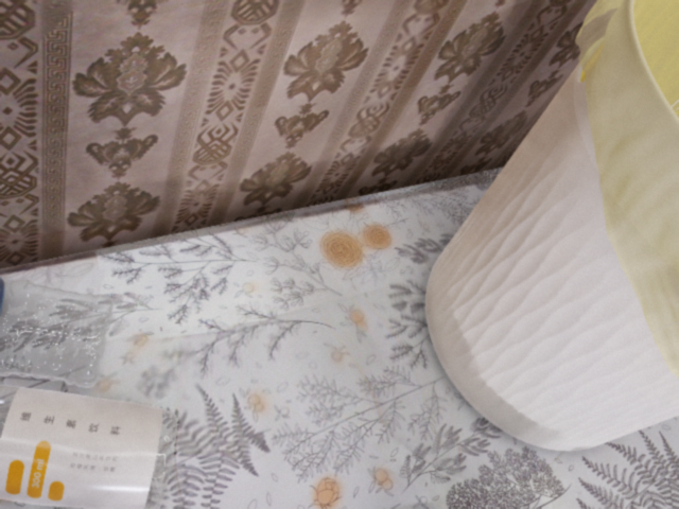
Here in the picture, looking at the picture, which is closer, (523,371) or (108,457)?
(108,457)

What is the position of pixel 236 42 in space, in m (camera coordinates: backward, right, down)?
(-0.435, -0.065, -0.133)

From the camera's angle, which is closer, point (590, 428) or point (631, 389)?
point (631, 389)

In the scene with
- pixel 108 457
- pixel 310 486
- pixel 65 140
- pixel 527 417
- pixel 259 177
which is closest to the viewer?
pixel 108 457

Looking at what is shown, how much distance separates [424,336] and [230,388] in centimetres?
17.7

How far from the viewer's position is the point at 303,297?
0.57 metres

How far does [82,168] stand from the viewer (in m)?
0.47

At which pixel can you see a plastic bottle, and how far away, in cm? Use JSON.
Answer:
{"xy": [55, 338], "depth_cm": 42.5}

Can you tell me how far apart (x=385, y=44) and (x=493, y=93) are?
0.599 ft

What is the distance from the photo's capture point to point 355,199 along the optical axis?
65.0cm

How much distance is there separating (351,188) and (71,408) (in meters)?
0.37

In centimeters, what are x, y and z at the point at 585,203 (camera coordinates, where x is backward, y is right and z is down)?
(-40.6, 14.4, -3.0)

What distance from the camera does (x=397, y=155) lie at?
673mm

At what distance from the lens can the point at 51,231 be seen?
513 mm

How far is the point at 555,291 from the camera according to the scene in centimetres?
44.5

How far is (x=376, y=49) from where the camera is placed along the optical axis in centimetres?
50.8

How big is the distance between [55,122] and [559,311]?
0.34m

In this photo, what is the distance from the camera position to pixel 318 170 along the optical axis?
623 millimetres
